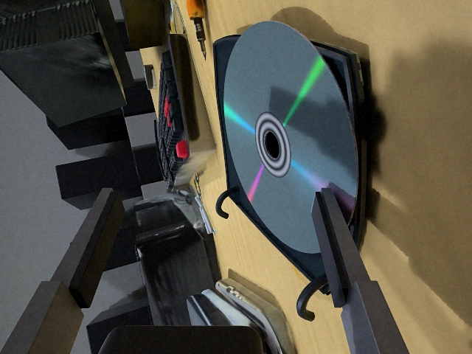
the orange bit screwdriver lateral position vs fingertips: left: 27 millimetres
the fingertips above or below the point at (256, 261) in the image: above
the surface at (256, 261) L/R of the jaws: right
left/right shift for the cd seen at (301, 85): right: 35 millimetres
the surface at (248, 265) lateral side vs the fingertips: right
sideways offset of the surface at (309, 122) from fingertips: right: 39 millimetres
